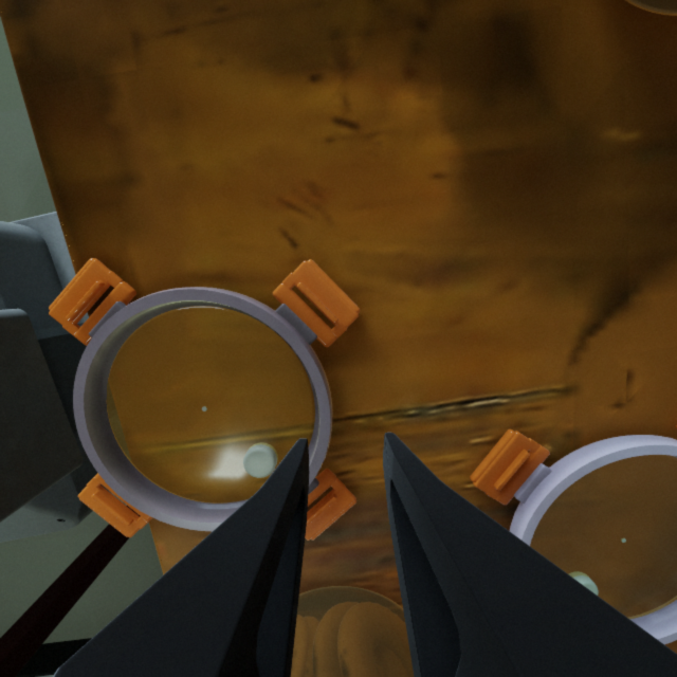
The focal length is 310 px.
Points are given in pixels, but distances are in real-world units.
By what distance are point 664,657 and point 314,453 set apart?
123mm

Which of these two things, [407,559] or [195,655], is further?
[407,559]

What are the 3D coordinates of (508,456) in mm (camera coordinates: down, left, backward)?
(58, -83, -155)

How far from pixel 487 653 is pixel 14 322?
1.294 ft

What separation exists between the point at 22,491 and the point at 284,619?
1.026 feet

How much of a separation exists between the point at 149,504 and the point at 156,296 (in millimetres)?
101

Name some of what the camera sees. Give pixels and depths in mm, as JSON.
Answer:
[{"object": "clear lid", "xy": [193, 434], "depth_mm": 153}]

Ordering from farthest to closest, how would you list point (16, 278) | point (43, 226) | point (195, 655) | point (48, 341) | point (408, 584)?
point (43, 226), point (16, 278), point (48, 341), point (408, 584), point (195, 655)

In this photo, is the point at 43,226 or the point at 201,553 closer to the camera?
the point at 201,553

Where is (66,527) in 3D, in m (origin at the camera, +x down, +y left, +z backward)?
(0.292, 0.421, -0.486)

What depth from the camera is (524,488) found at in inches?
6.15

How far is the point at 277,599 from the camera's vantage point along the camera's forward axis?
8.0 cm

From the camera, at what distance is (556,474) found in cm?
15.1

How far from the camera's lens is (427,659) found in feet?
0.229

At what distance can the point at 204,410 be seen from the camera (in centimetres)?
15.1

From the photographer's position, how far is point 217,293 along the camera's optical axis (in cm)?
13.3

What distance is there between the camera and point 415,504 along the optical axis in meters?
0.068

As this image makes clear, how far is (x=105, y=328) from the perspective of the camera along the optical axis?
13.6 cm
